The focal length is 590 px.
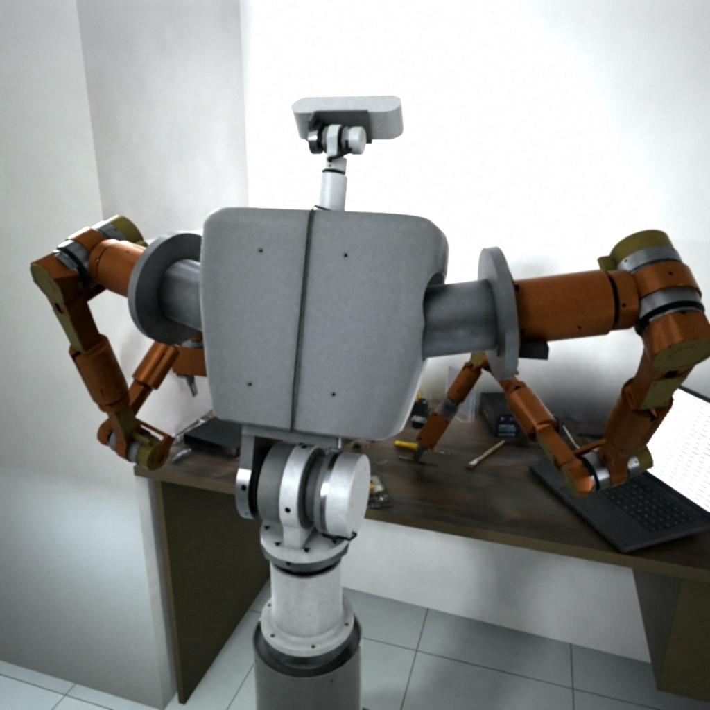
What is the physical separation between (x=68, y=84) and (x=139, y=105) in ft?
0.521

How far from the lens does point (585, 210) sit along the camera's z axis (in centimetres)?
146.4

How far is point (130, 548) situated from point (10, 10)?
1175 millimetres

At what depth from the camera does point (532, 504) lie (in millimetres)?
1231

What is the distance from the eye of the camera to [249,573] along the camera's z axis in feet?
6.376

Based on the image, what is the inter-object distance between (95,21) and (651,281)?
108.2 cm

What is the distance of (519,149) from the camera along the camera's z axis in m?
1.472

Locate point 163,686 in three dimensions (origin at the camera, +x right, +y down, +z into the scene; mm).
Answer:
(-513, 889, 1593)

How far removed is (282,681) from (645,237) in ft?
2.467

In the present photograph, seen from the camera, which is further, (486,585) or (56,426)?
(486,585)

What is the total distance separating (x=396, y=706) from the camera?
1.623 m

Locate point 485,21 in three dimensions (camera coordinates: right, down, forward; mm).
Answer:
(310, -795, 1414)

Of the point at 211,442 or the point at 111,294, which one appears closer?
the point at 111,294

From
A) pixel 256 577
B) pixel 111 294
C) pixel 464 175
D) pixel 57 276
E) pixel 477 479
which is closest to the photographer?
pixel 57 276

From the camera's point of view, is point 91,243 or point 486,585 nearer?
point 91,243

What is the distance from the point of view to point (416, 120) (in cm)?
153.2

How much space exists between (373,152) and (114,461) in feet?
3.345

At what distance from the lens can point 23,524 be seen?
154.4 centimetres

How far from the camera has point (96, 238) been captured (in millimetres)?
927

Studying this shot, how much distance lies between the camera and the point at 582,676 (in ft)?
5.656

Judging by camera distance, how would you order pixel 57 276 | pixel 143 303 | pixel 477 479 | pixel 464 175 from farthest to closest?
pixel 464 175 → pixel 477 479 → pixel 57 276 → pixel 143 303

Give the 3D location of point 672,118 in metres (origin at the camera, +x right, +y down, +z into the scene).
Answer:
(0.722, -0.538, 1.348)

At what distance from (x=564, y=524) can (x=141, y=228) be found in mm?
1082
